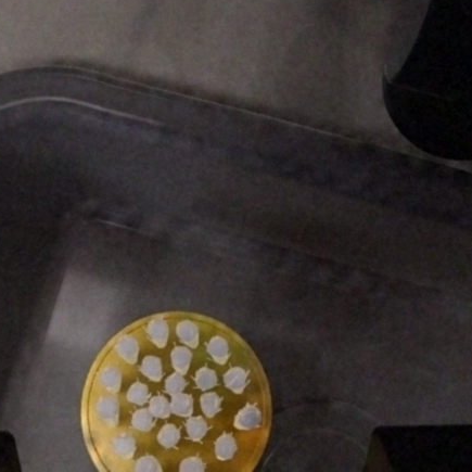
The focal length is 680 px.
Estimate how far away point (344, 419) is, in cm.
20.4
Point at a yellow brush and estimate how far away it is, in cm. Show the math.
Pixel: (206, 370)
Edges: (83, 391), (270, 391)
Size in pixels = 270 - 83 = 187 px
True size ≈ 3.9 cm
Depth = focal length × true size / size in pixels = 680 × 3.9 / 187 = 14.2 cm
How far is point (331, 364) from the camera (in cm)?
20.7
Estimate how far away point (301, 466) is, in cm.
20.1
